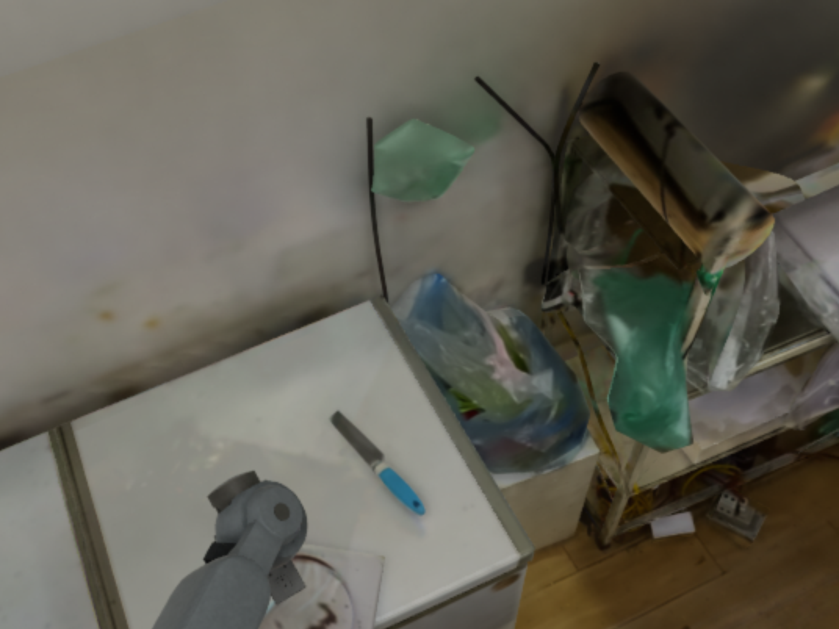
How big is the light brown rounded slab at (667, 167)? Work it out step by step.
Real span ~ 34.1 cm
Edge pixels: (591, 89), (751, 253)
Span in the image = sqrt((751 - 591)**2 + (253 - 89)**2) = 229 px
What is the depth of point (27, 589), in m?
1.247
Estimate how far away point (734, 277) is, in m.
1.615
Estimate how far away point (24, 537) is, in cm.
129.5
